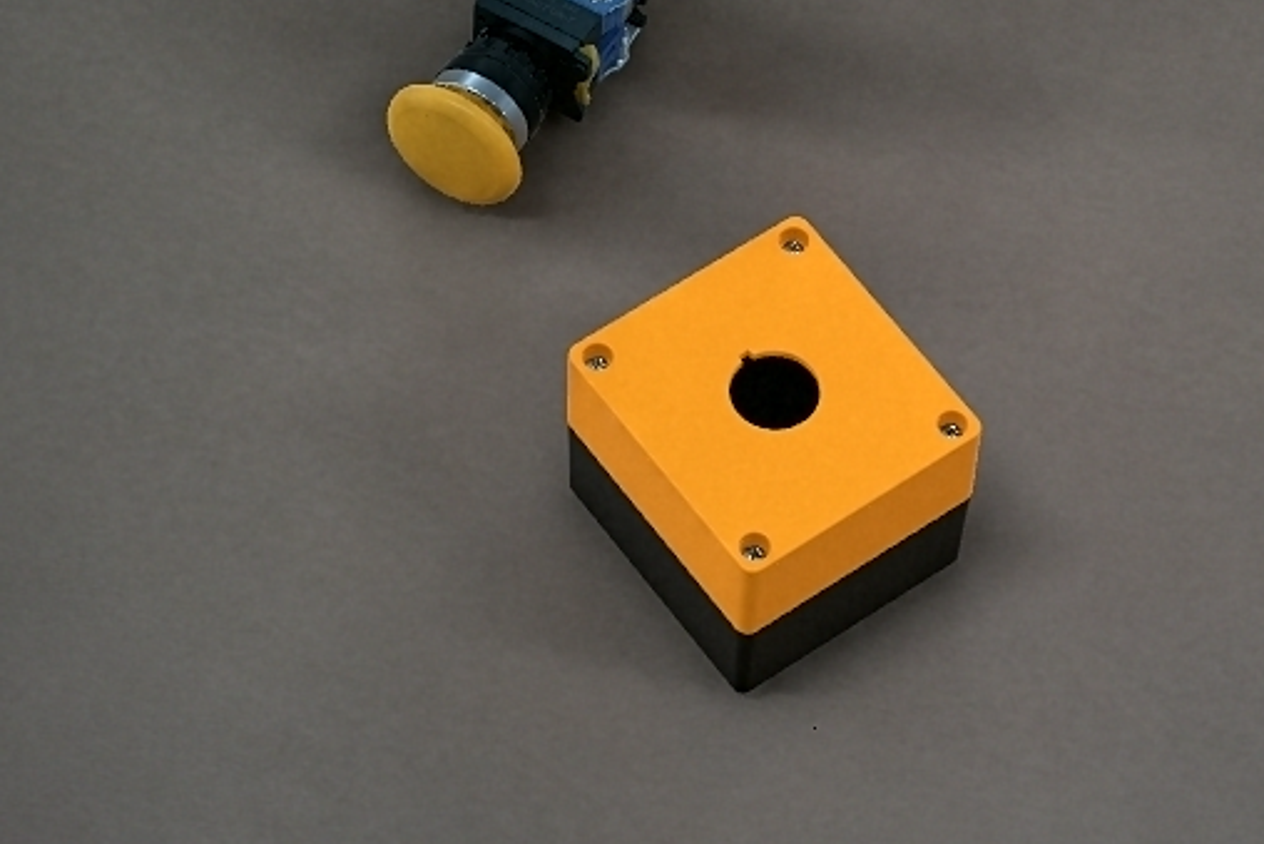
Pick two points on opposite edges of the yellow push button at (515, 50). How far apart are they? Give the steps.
True size ≈ 3.8 cm
Endpoints: (473, 19), (588, 104)
Apparent size = √((588 − 473)² + (104 − 19)²) = 143 px
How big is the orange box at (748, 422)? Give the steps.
True size ≈ 10.1 cm
Endpoints: (650, 298), (892, 602)
Apparent size = √((892 − 650)² + (602 − 298)²) = 389 px
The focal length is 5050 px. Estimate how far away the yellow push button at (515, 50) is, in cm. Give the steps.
Distance from the camera = focal length × true size / apparent size = 5050 × 3.8 / 143 = 134.2 cm
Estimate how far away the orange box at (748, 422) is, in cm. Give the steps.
Distance from the camera = focal length × true size / apparent size = 5050 × 10.1 / 389 = 131.1 cm
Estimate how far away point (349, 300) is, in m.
1.32
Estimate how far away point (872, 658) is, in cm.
127.8
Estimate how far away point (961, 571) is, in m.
1.29
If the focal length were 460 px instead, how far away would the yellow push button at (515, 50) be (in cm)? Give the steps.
Distance from the camera = focal length × true size / apparent size = 460 × 3.8 / 143 = 12.2 cm
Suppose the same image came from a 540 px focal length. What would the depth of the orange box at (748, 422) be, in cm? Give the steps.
Distance from the camera = focal length × true size / apparent size = 540 × 10.1 / 389 = 14.0 cm
